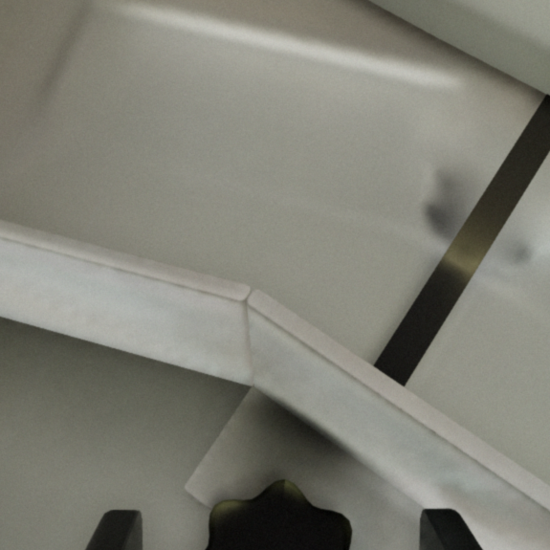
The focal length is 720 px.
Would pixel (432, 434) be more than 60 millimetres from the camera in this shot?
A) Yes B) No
A) Yes
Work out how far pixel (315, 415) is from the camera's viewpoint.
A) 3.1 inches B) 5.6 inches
B) 5.6 inches
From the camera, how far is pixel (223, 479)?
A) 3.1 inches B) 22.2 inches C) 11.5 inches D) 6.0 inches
D) 6.0 inches
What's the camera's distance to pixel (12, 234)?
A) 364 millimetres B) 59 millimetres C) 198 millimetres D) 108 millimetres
D) 108 millimetres
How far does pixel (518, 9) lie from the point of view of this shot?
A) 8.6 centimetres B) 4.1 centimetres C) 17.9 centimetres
C) 17.9 centimetres
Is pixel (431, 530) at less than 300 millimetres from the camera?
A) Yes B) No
A) Yes
